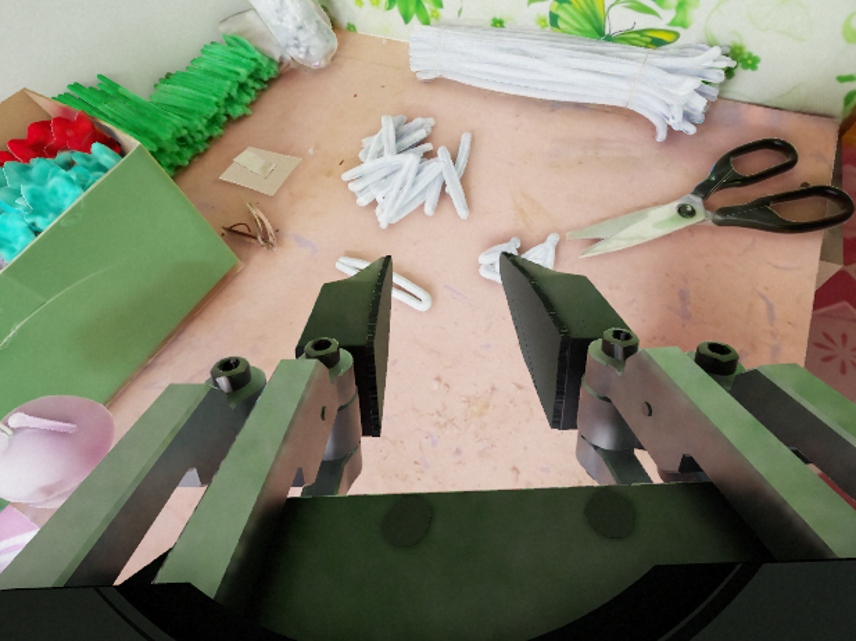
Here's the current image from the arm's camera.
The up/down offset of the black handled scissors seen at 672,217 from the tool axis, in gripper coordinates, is 2.2 inches down.
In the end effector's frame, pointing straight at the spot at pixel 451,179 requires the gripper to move down.
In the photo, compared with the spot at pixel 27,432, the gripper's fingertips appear higher.
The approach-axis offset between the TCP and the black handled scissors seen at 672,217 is 9.0 inches.
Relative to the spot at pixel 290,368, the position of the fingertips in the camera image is higher.
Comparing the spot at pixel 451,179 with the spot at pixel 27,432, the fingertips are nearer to the spot at pixel 27,432.
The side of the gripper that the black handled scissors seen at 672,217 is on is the right.
